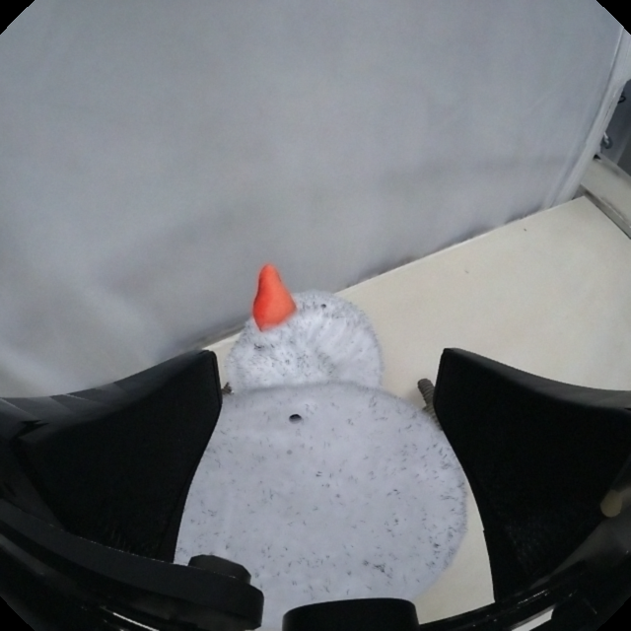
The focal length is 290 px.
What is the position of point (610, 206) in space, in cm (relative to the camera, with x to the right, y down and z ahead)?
(87.6, -32.3, 49.7)

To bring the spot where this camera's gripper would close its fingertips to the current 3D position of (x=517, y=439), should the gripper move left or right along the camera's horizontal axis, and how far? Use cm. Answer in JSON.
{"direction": "right", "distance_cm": 3.8}

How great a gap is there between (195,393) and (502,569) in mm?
89

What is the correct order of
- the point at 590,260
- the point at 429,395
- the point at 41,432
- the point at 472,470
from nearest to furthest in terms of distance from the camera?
the point at 41,432, the point at 472,470, the point at 429,395, the point at 590,260

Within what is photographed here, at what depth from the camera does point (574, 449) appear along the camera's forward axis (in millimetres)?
30

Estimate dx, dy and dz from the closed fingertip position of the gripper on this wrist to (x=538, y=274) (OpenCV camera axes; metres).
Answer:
(0.296, -0.075, 0.218)

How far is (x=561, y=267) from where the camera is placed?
0.320 m

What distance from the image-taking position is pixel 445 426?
81mm

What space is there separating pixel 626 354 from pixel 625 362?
0.017 m

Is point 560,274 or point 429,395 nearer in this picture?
point 429,395

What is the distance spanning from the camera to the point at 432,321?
265 millimetres

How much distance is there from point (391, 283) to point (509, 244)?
213 mm

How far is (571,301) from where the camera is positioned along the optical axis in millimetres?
284

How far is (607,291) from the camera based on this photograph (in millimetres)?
298

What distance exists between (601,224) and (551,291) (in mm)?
425

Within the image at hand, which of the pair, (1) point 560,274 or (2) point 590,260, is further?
(2) point 590,260

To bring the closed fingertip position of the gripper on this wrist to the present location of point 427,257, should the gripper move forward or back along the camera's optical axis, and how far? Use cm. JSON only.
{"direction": "forward", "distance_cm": 22.6}

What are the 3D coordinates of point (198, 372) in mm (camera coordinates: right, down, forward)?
(-32, 15, 74)

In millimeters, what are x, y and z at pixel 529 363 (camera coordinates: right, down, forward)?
(217, 48, 236)

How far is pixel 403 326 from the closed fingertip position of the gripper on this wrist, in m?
0.189

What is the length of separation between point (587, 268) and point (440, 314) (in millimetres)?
333

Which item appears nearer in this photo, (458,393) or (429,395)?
(458,393)

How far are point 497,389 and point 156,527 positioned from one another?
8.0cm

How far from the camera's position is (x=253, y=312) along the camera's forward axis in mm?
166

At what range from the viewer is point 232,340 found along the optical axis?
254mm

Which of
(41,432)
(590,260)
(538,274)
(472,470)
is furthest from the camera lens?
(590,260)

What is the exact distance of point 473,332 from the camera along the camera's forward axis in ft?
0.847
